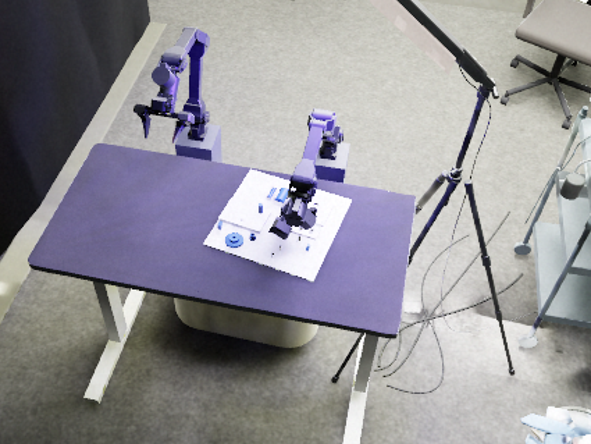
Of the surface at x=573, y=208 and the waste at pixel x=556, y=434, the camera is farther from the surface at x=573, y=208.
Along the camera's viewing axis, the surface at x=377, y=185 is 3.73 m out.
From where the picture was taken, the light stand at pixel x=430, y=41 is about 1.90 m away.
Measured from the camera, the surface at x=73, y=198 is 2.40 m away.
